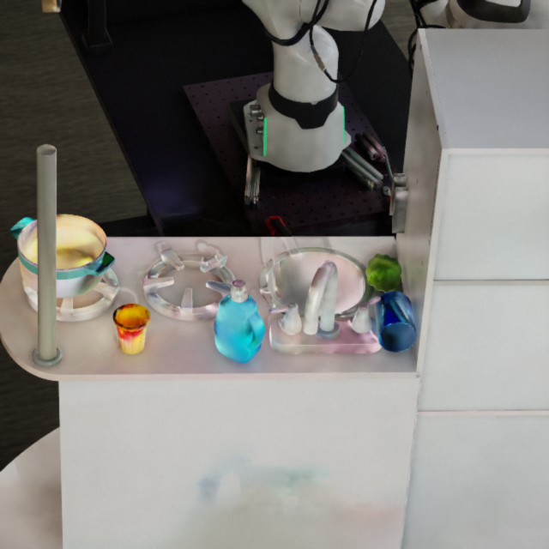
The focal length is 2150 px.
Give me the direct distance from the surface at 310,187 to the blue bottle at 245,334.
92 centimeters
What is the depth value of the surface at 344,98?
403 centimeters
what is distance of the blue bottle at 245,334 to the camera
294 centimeters
